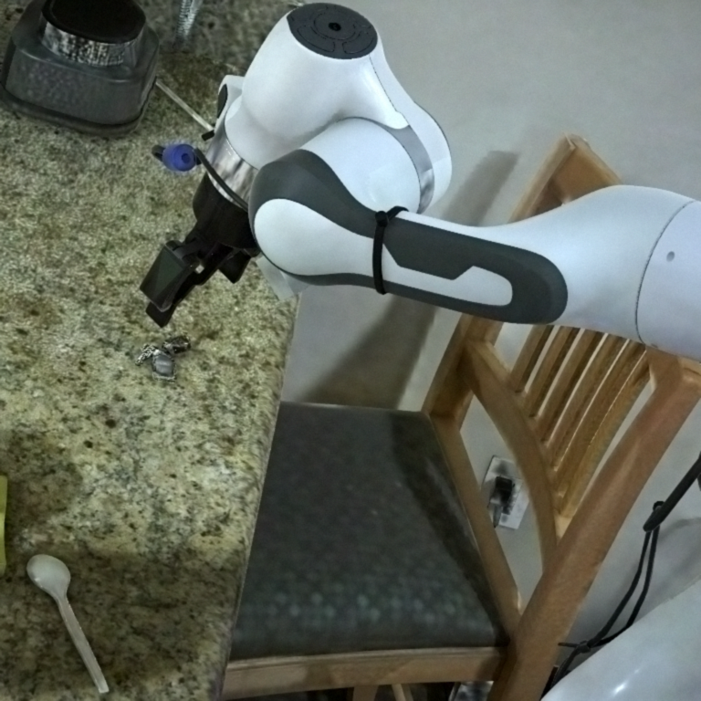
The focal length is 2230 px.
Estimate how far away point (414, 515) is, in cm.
268.8
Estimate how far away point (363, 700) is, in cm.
324.9
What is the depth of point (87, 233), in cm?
240.5
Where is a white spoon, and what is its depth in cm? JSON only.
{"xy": [50, 568], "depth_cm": 197.1}
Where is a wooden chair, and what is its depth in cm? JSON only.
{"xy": [371, 589], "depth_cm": 257.0}
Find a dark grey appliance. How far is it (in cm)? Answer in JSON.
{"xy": [113, 72], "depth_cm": 252.4}
